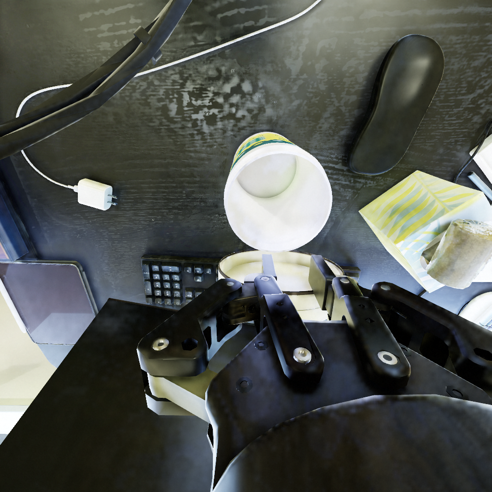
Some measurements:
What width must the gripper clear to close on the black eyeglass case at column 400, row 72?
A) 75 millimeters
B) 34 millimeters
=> A
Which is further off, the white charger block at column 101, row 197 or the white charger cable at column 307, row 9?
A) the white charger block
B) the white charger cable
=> A
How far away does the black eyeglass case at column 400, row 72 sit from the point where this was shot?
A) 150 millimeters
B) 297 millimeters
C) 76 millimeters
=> B
